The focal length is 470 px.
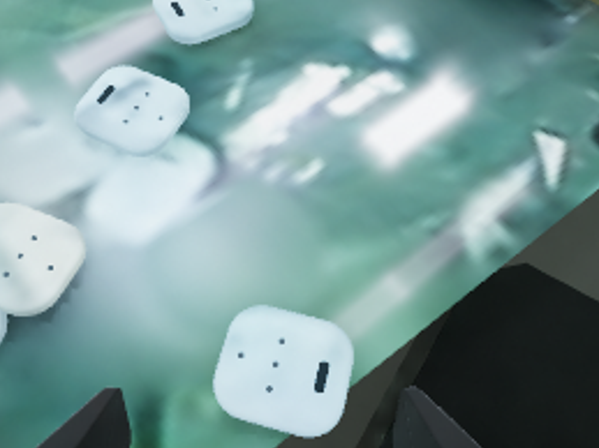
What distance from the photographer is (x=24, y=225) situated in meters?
0.142

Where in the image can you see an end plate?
(313, 363)

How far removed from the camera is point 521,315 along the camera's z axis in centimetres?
69.2

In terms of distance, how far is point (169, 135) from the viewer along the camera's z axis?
164mm

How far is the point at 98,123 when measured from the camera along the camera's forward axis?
16.3cm

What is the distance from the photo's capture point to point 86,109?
0.544 feet

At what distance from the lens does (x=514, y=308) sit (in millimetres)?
696

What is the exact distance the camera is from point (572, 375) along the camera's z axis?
2.153ft

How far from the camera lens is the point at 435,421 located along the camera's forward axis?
0.238ft

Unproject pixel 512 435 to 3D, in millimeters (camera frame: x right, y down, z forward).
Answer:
(271, 280, 615)
